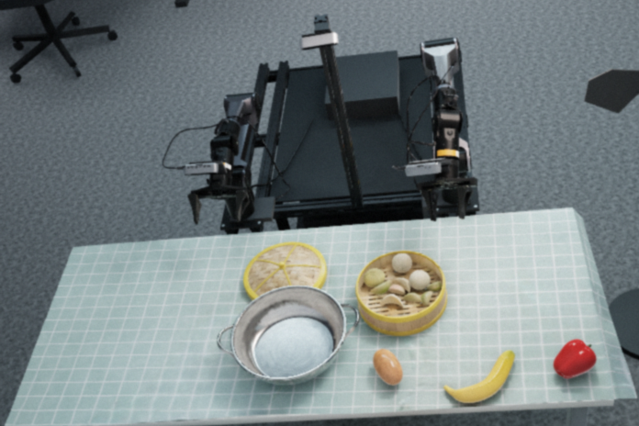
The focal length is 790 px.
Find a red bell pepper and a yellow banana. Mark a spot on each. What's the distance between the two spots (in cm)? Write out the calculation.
Red bell pepper: pixel (573, 352), depth ≈ 171.1 cm
Yellow banana: pixel (485, 387), depth ≈ 171.2 cm
Difference in the image plane ≈ 20.5 cm
Depth difference = 171.2 − 171.1 = 0.1 cm
Total distance = √(difference in the image plane² + depth difference²) = √(20.5² + 0.1²) = 20.5 cm
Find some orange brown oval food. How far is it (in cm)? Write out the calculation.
Location: (381, 361)
Edge pixels: (379, 349), (396, 384)
Span in the image = √((396 − 379)² + (384 − 349)²) = 39 px
Actual span ≈ 9.0 cm
Distance from the camera = focal length × actual span ÷ span in the image = 790 × 9.0 ÷ 39 = 182.3 cm
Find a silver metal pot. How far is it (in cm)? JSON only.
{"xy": [280, 348], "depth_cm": 191.6}
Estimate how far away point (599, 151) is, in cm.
333.0
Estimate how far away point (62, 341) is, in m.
2.039
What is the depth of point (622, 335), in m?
2.656
